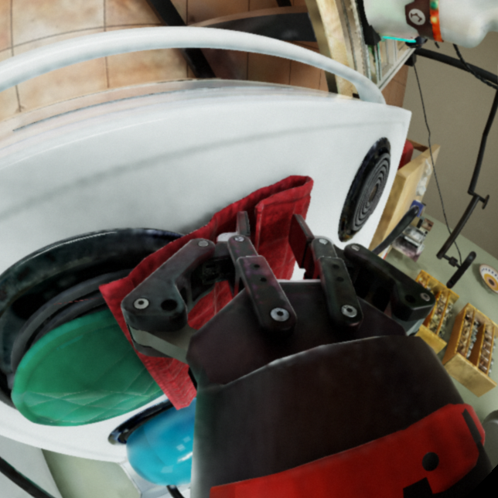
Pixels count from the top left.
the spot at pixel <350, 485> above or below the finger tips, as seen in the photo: Below.
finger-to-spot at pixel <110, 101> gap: 24.1 cm.
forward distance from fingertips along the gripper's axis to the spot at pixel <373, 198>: 20.0 cm.
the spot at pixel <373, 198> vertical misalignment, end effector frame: Down by 4.3 cm.
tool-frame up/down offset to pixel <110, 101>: Up by 10.3 cm.
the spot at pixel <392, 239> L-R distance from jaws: Right by 24.3 cm.
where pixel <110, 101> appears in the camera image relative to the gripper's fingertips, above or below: Above.
